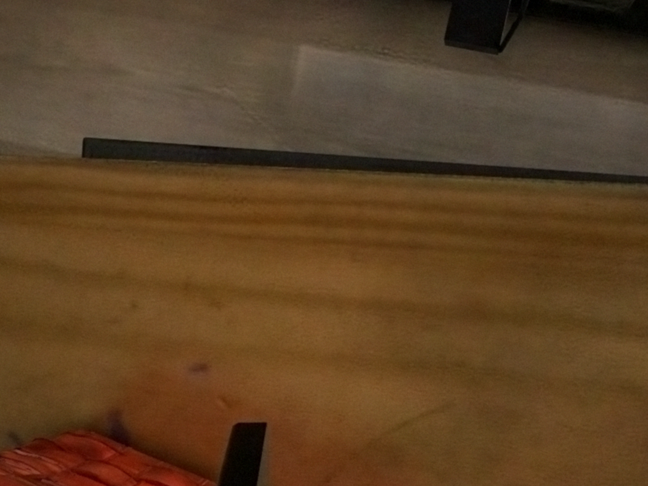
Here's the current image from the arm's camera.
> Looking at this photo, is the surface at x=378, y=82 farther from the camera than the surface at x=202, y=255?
Yes.
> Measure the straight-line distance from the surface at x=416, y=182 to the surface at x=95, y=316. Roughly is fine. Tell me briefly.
5 inches or so.
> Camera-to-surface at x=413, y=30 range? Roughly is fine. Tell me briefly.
It's about 48 inches away.
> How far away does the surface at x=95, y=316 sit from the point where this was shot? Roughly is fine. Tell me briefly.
Somewhere near 12 inches.
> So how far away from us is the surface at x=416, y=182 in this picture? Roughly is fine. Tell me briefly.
11 inches from the camera.
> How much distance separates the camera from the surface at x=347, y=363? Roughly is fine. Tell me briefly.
Looks like 11 inches.
